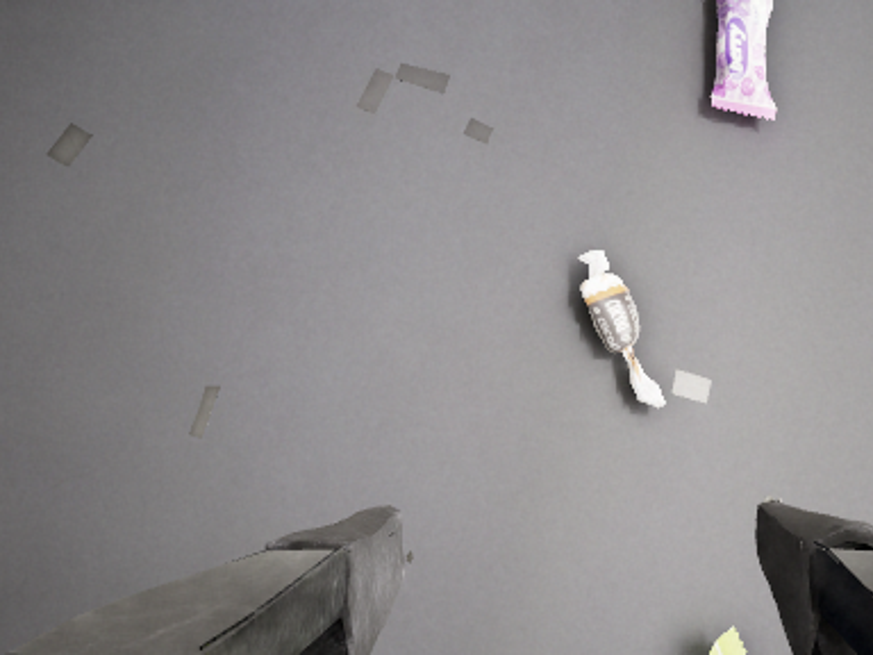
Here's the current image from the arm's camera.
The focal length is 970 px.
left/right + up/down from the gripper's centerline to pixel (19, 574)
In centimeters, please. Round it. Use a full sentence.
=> The in-plane displacement between the gripper axis and pixel (19, 574) amounts to 16 cm left and 8 cm down.
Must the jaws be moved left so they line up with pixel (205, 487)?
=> yes
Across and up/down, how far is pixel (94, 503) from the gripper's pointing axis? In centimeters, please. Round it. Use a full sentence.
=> The alignment correction needed for pixel (94, 503) in the tool frame is 14 cm left and 7 cm down.
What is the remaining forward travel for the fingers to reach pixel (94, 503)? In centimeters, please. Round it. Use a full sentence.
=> The forward distance from the fingertips along the approach axis to pixel (94, 503) is 10 cm.
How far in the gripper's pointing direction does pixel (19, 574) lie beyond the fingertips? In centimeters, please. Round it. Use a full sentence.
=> The approach depth from the fingertips to pixel (19, 574) is about 9 cm.
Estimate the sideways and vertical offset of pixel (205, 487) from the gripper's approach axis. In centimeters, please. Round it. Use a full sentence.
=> Aligning the claw with pixel (205, 487) in the tool frame takes 11 cm left and 7 cm down.
